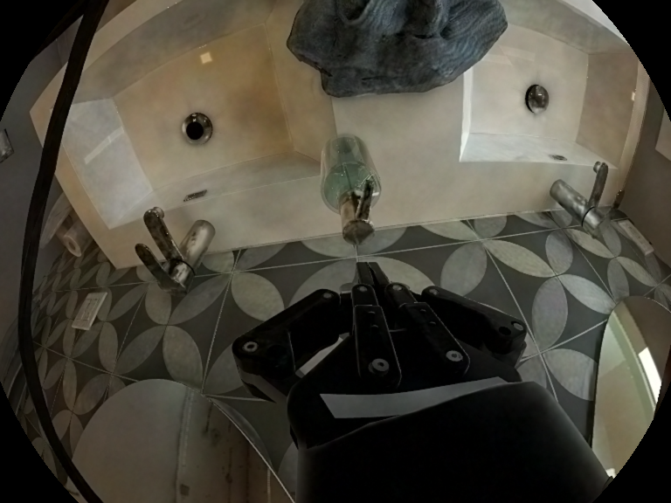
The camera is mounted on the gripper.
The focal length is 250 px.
**The chrome tap at [197, 235] and the faucet handle at [169, 280]: which is further from the camera?**
chrome tap

**what is distance of the pump bottle at [336, 166] to the camera
Give it in m. Leave out the unit.**
0.249

**Does the gap between the lens and the surface at [359, 116] exceed 0.2 meters? Write 1 for yes and 0 for no.**
1

**Between the surface at [180, 100] and the surface at [112, 385], which is at greater depth?**
surface at [180, 100]

**By what amount is the surface at [128, 162] deeper than the surface at [259, 467], in m? Leave out the unit.**
0.229

**how far is the pump bottle at [336, 166] from the chrome tap at [197, 235] in real life
Give it in m. Leave out the unit.**
0.284

